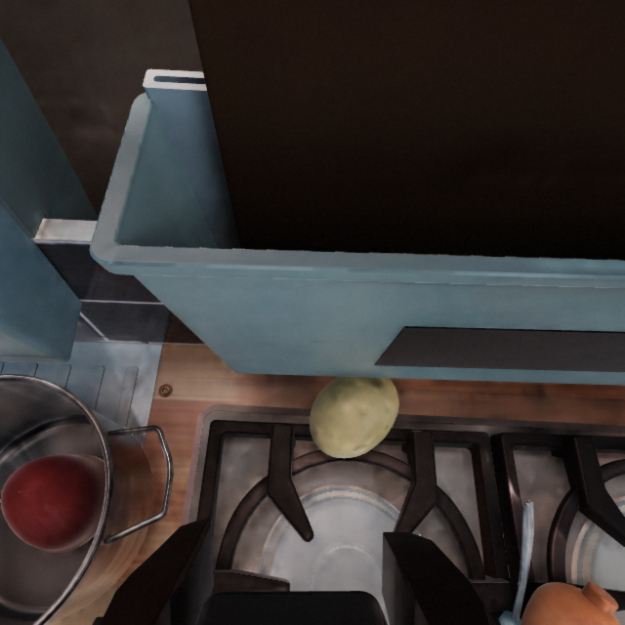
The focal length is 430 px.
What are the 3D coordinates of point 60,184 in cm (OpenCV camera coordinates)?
(-9.9, -5.0, 16.8)

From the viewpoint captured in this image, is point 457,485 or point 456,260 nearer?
point 456,260

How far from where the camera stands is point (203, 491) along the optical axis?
0.626 ft

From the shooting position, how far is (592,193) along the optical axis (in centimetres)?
11.3

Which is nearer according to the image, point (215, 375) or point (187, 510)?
point (187, 510)

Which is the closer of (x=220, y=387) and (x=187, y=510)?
(x=187, y=510)

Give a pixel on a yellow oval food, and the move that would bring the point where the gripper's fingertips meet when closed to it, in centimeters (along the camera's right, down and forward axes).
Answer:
[346, 433], offset (1.7, -2.6, 4.1)

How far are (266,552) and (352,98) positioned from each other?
0.181m

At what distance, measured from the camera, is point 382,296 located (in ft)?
0.313

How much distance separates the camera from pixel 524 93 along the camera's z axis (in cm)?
8.7

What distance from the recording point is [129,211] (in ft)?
0.278

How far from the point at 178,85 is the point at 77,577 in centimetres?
14.9

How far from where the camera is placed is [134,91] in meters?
0.261

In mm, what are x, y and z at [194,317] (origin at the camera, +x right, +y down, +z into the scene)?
(-31, 1, 114)

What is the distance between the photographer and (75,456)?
194 mm

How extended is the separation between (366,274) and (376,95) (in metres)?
0.039

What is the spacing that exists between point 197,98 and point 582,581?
23.7 cm

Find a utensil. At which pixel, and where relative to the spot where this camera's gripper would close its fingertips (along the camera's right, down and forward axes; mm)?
(527, 509), offset (88, 2, 34)

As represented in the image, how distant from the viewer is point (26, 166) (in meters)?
0.146
